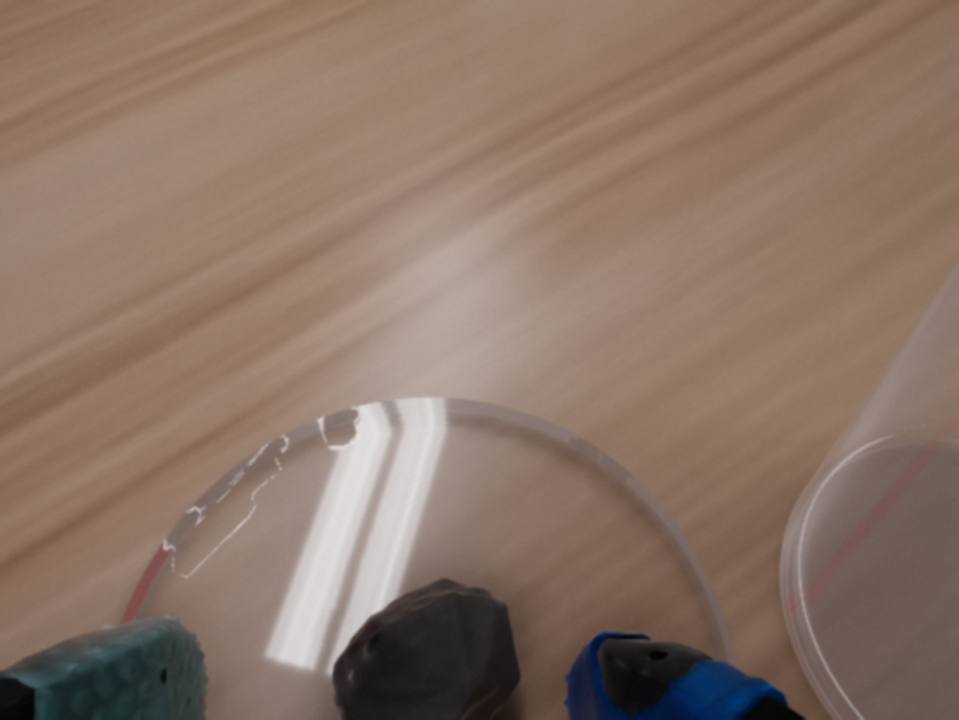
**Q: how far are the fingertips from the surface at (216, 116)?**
136 mm in a straight line.

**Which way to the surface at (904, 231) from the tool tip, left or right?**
I'm going with right.

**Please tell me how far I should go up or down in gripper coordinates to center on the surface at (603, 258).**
The gripper should go 38 mm up.

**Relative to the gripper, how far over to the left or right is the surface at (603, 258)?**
Something like 35 mm to the right.

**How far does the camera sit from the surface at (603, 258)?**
It's about 173 mm away.

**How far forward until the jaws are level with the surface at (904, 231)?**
About 83 mm along the axis.

